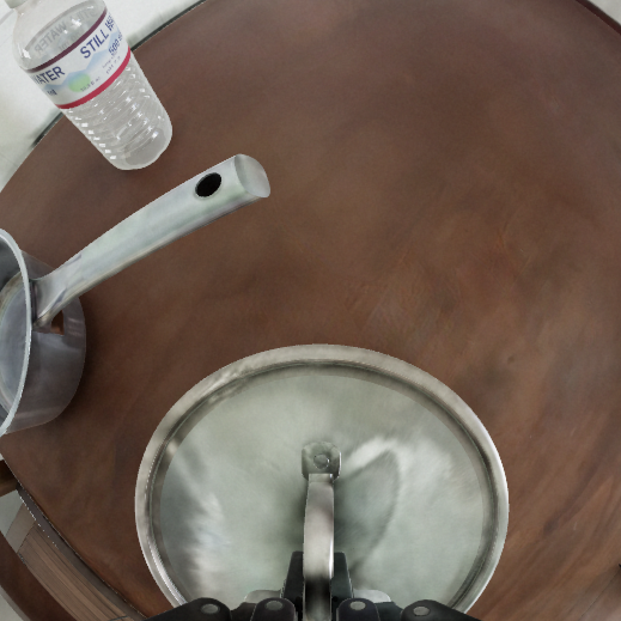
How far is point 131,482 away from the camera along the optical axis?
0.23 meters

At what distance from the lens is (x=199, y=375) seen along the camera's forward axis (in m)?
0.24

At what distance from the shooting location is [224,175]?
0.451 ft

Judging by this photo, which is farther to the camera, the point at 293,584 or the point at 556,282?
the point at 556,282

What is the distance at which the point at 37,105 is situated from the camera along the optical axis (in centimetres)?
25.9

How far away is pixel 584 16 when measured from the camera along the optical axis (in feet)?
0.99

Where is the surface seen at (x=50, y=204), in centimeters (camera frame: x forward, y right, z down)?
(26.7, -24.8, -10.3)

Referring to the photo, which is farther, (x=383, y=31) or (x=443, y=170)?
(x=383, y=31)

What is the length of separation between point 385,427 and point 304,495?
0.05 m

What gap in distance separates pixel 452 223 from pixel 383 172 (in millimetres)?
65

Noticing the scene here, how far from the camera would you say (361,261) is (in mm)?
245

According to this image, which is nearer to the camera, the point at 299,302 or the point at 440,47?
the point at 299,302

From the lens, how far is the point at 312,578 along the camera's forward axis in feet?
0.32

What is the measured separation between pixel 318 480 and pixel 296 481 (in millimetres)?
12

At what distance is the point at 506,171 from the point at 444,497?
0.840 ft

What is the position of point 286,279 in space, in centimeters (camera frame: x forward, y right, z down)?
(24.5, -1.7, -2.1)

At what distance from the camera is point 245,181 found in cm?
13.8
